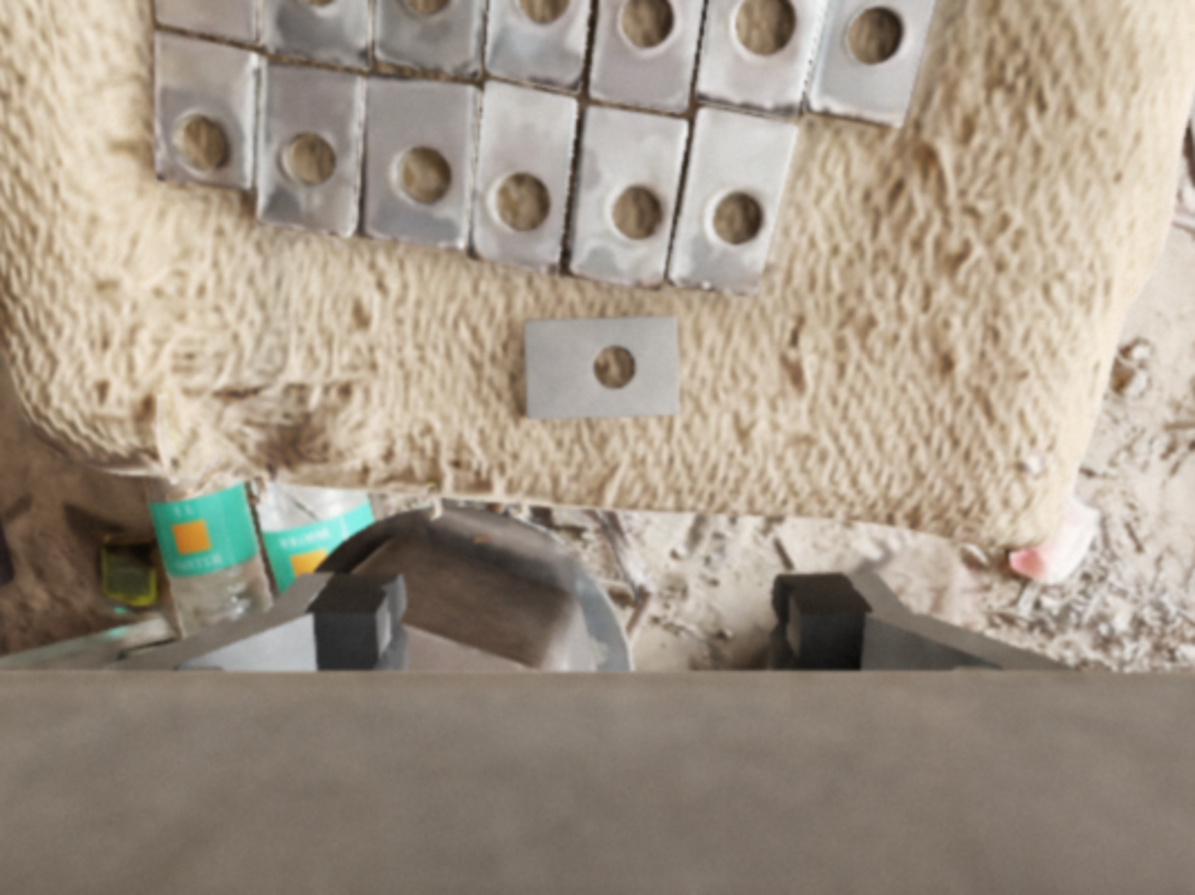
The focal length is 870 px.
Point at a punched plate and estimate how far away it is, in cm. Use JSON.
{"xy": [749, 79], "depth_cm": 19.7}
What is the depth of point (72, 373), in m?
0.21
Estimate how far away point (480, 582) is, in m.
0.35
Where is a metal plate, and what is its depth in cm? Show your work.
Pixel: (566, 342)
Edge pixels: (524, 370), (678, 365)
Apparent size = √((678 - 524)² + (370 - 365)²) = 154 px
Physical size ≈ 3.8 cm
Distance from the camera = focal length × physical size / apparent size = 870 × 3.8 / 154 = 21.5 cm
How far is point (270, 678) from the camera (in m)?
0.08
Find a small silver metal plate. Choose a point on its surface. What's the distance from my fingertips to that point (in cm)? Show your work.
Where the fingertips would meet: pixel (588, 615), depth ≈ 13.2 cm
Small silver metal plate: pixel (445, 37), depth ≈ 19.5 cm
Ahead = object depth - fingertip depth = 19.5 - 13.2 = 6.3 cm
Right of the fingertips ≈ -3.2 cm
Down from the fingertips ≈ -11.8 cm
Total distance = √(ahead² + right² + down²) = √(6.3² + (-3.2)² + (-11.8)²) = 13.8 cm
